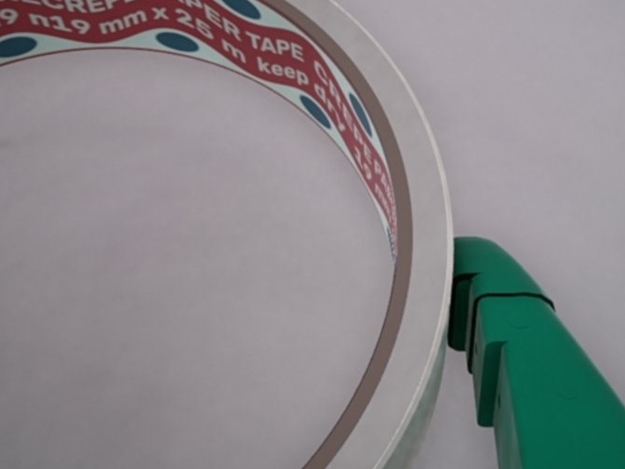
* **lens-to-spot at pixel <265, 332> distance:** 7 in
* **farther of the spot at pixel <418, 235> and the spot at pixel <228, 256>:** The spot at pixel <228, 256>
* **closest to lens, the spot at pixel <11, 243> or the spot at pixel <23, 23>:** The spot at pixel <23, 23>
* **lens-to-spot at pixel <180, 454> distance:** 6 in
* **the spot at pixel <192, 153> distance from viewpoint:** 7 in
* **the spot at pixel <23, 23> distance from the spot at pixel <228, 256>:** 2 in
